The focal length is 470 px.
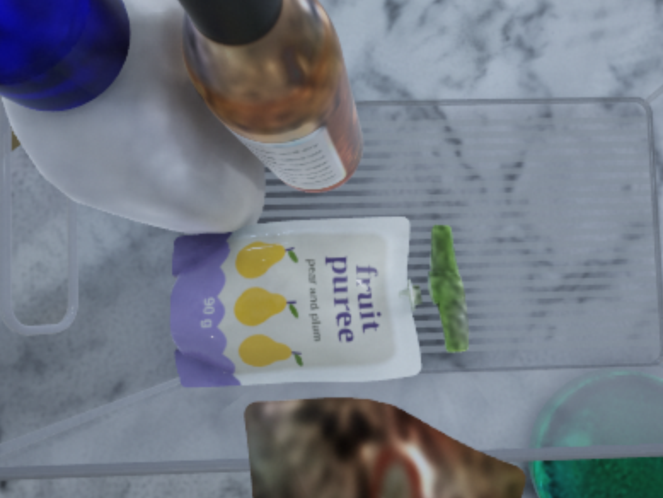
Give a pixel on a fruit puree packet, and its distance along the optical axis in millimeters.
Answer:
(256, 283), 216 millimeters

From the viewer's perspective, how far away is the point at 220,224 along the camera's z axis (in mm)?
211

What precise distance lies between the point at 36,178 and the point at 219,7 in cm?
20.1

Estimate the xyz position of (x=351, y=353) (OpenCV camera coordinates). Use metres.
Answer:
(0.010, 0.049, 0.216)

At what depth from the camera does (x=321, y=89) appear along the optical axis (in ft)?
0.490

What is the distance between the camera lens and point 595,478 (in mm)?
206

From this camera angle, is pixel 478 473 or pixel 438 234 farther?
pixel 438 234

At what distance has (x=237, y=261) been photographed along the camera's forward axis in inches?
8.69

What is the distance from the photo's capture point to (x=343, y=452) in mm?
61

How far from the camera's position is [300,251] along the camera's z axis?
22.2 cm

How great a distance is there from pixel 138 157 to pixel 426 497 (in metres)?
0.122

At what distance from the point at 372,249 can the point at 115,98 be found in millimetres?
122

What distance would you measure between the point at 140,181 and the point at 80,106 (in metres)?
0.023

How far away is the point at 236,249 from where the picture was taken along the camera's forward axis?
0.739 feet

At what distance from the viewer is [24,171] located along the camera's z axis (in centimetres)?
27.5

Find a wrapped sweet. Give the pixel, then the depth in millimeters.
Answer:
(413, 490), 59 millimeters

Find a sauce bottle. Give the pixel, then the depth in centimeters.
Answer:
[295,58], 13.9 centimeters

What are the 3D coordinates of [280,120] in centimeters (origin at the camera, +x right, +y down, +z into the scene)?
(-1.4, -3.8, 15.1)

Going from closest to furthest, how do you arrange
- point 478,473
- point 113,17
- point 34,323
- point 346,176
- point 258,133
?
point 478,473 → point 113,17 → point 258,133 → point 346,176 → point 34,323

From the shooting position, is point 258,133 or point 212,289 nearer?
point 258,133
